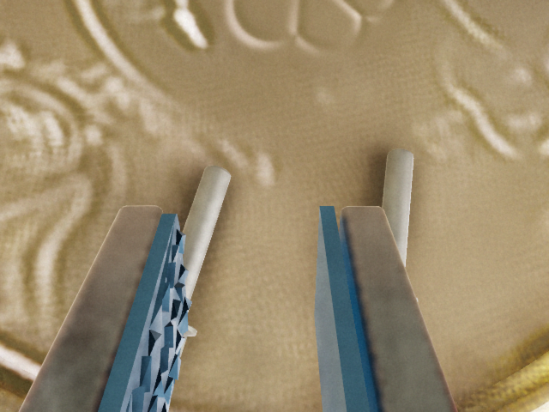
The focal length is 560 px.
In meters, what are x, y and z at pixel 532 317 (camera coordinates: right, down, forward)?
(0.059, 0.026, 0.129)

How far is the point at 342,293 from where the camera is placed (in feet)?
0.201

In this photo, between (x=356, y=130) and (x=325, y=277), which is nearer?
(x=325, y=277)

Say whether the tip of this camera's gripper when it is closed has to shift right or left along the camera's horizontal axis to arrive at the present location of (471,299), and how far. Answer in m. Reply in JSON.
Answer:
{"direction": "right", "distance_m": 0.048}

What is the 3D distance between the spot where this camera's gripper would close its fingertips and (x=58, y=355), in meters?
0.034

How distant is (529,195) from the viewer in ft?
0.449

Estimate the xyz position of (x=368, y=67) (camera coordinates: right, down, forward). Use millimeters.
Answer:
(23, -35, 139)

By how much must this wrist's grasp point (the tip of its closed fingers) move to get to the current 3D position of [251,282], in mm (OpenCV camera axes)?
(-2, 8, 38)

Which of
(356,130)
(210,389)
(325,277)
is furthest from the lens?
(356,130)

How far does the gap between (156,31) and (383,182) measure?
0.065 m

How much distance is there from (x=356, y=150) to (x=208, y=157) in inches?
1.38

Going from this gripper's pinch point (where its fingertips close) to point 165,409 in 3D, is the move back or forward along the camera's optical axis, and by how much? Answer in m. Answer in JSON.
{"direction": "back", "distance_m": 0.017}

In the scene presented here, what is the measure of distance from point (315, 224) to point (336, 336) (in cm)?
7.1

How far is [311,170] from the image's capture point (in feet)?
0.425

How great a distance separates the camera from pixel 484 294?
12.8 cm

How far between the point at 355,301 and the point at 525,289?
84 mm

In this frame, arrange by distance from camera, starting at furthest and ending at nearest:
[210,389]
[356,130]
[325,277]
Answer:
[356,130]
[210,389]
[325,277]

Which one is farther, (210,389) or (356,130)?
(356,130)

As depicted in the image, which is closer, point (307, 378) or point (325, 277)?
point (325, 277)

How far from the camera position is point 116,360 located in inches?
2.13

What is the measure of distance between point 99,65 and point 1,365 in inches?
2.65

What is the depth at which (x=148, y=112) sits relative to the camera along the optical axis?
12.7 cm

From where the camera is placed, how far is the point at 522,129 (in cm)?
14.2

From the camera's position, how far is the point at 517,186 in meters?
0.137

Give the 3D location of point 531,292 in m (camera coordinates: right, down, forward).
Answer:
(0.060, 0.020, 0.130)

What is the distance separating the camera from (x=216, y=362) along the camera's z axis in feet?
0.378
